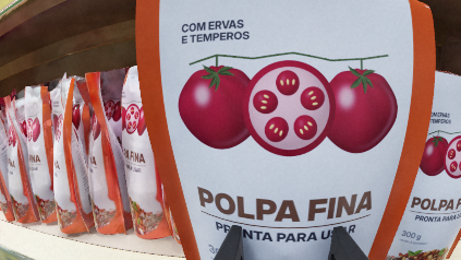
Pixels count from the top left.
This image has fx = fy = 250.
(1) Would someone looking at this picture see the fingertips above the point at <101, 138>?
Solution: No
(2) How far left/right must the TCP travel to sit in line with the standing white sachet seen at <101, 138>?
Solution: Left: 6.6 in
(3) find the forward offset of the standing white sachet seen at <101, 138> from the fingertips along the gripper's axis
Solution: ~4.2 in
